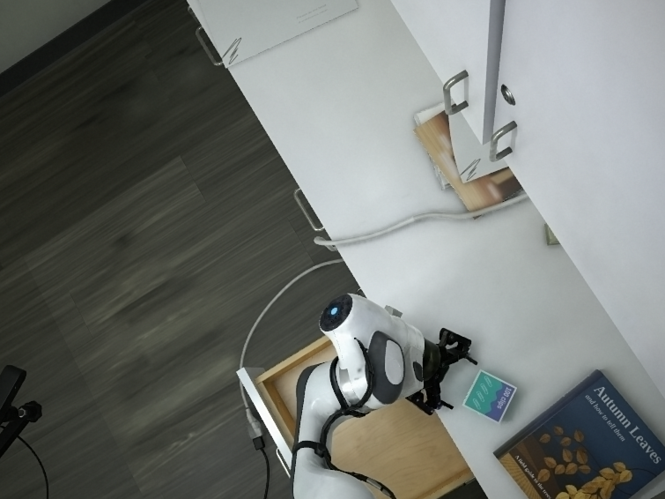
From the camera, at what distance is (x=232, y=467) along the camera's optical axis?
2.387 m

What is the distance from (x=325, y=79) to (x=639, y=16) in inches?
47.05

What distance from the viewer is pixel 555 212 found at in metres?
0.925

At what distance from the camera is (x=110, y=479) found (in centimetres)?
244.5

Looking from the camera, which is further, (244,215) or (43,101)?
(43,101)

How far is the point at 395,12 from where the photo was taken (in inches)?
62.81

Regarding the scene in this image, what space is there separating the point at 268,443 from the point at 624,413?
4.160 ft

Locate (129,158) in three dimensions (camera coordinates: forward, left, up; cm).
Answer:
(259.9, 66.9, 30.0)

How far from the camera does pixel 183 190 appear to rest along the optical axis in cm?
254.9

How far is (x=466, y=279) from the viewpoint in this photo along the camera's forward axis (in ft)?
4.891

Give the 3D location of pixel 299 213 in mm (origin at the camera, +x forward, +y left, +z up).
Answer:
(2471, 102, 112)

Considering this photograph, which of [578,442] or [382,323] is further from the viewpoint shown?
[578,442]

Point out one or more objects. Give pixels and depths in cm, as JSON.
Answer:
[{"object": "power cord", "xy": [417, 217], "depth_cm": 150.5}, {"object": "magazine", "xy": [441, 151], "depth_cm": 151.1}, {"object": "hardcover book", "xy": [606, 450], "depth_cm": 136.3}]

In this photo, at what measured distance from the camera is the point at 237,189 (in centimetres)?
251.9

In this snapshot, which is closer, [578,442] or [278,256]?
[578,442]

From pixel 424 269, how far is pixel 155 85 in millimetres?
1472

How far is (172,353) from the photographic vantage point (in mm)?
2473

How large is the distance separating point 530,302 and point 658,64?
41.36 inches
